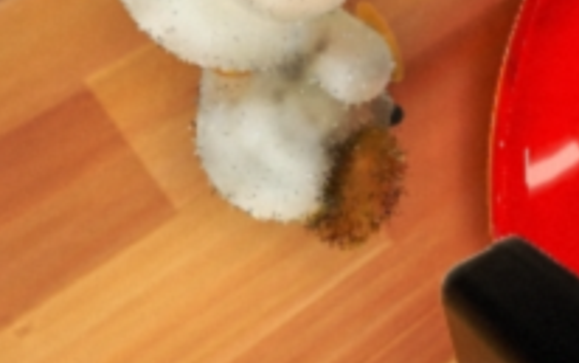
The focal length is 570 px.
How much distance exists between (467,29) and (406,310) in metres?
0.062

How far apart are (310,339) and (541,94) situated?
7.2 cm

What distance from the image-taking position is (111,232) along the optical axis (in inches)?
4.45

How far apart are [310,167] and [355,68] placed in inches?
0.70

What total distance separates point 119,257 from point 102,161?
0.018m

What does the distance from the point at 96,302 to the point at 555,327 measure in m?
0.096

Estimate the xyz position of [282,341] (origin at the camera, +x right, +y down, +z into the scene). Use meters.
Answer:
(0.000, 0.032, 0.120)

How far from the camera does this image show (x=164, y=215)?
0.114m

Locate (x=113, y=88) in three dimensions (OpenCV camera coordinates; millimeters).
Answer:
(-32, -18, 110)

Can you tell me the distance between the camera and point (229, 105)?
0.085m

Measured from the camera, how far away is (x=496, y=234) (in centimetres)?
10.1

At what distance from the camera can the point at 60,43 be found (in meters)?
0.108

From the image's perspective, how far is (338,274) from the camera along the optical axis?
0.392ft

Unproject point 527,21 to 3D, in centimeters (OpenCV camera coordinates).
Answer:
(4.4, -2.9, 9.6)

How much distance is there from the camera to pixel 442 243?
4.78 inches

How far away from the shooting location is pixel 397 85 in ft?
0.380

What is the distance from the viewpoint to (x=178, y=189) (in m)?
0.114
